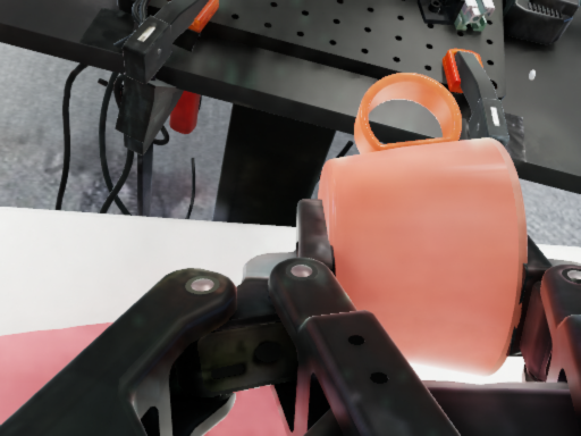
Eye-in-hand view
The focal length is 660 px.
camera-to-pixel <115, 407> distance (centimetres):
9
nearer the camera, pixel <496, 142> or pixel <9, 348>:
pixel <496, 142>
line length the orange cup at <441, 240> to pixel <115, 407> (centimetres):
8
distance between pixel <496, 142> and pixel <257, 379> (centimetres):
8
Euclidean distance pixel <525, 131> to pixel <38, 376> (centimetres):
39
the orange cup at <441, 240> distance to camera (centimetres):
14
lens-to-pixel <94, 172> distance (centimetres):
132
